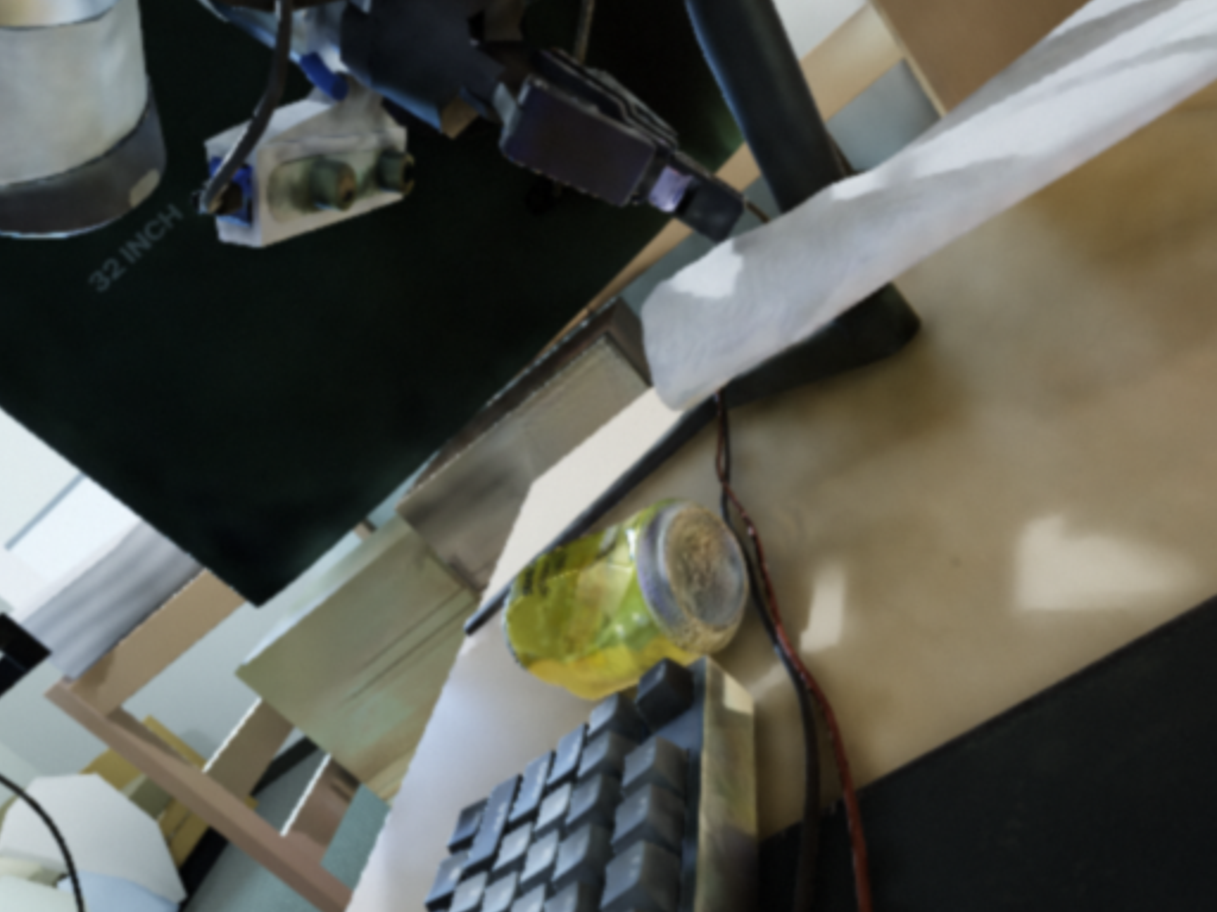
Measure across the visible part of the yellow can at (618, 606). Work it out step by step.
True span ~ 12.1 cm
Opposite edges: (511, 655), (741, 552)
Apparent span = sqrt((741 - 511)**2 + (655 - 552)**2) = 252 px
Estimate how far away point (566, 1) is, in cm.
58.5
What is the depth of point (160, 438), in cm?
50.4
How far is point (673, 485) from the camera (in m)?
0.548
